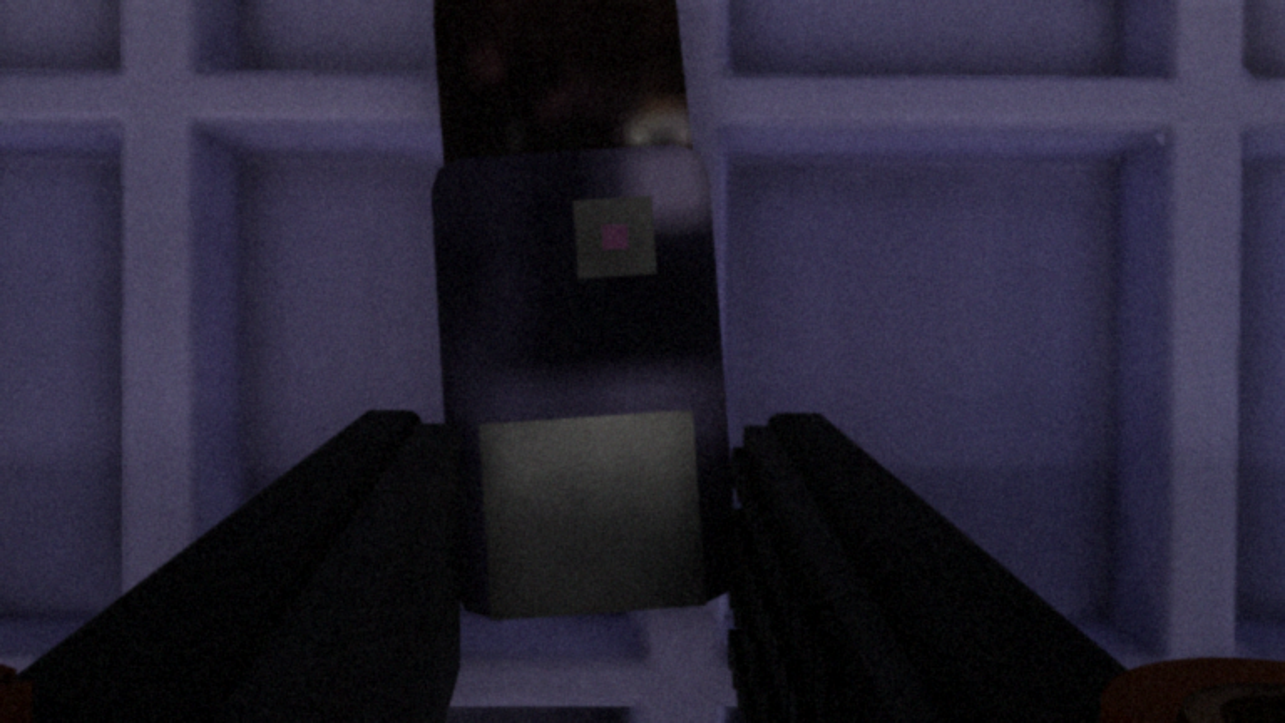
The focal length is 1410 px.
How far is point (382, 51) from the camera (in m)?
0.157
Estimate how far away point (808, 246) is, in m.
0.158
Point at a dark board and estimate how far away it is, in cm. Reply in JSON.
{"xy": [561, 404], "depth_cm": 11.0}
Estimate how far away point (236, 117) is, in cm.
14.5
